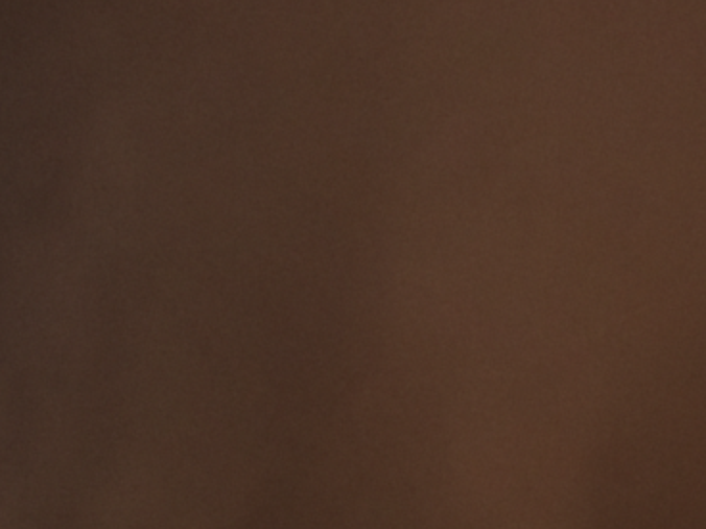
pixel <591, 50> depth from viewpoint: 213 millimetres.
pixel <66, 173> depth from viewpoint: 222 millimetres.
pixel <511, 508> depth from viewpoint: 217 millimetres.
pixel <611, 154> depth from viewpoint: 213 millimetres.
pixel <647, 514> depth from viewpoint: 215 millimetres.
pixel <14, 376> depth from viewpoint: 224 millimetres.
